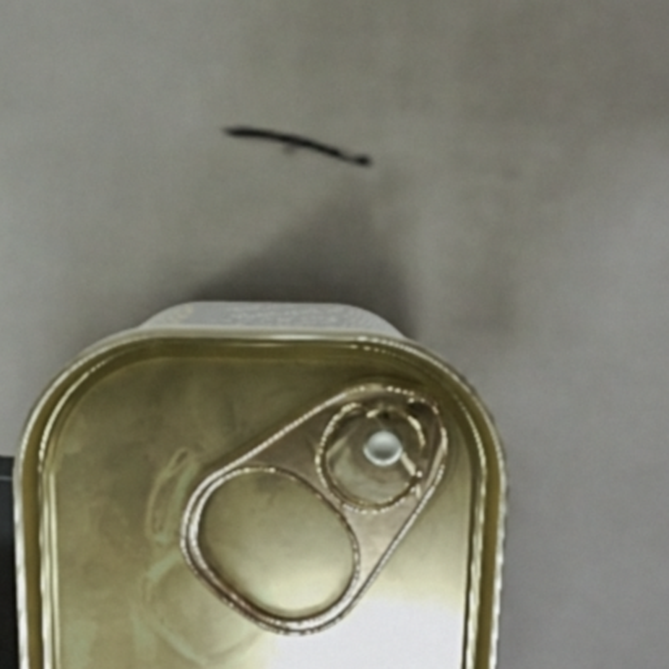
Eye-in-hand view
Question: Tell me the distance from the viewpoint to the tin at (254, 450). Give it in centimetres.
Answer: 10.0 cm

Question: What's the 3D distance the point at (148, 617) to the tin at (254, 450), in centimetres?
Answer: 2.5 cm

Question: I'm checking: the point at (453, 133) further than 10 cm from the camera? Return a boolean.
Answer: True

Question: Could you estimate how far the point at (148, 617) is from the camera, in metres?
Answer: 0.103 m

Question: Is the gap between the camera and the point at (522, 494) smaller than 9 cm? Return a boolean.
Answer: False

